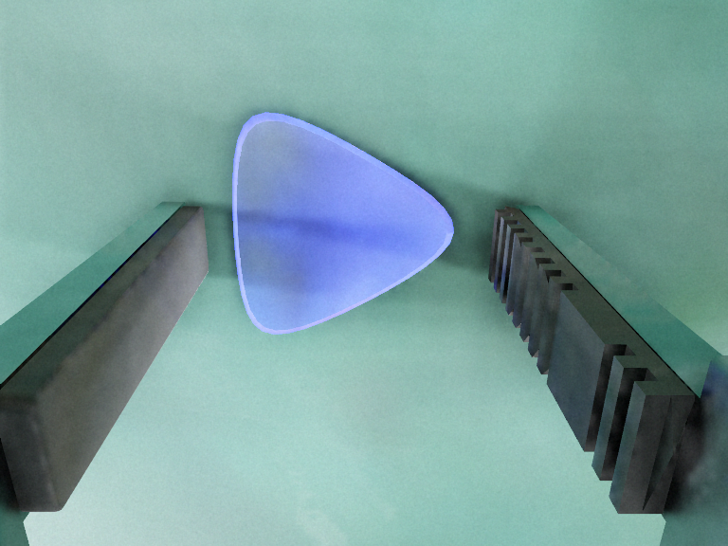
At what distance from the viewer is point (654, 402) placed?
4.5cm

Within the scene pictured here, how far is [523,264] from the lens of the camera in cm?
7.8

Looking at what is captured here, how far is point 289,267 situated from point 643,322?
0.185 feet

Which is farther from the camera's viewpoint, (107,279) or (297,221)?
(297,221)

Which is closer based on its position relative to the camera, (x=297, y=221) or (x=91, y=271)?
(x=91, y=271)

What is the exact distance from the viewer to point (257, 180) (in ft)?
0.30

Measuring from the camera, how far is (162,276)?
0.07 m

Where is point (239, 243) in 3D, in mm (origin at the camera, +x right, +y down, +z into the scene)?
(-20, -5, 94)

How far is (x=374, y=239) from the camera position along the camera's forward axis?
0.310ft

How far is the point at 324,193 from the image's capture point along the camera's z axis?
0.09 metres

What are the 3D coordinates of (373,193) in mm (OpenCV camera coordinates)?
(2, -12, 92)

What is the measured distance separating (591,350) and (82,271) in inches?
2.17

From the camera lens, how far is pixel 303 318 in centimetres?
10.0

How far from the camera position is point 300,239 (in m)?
0.09
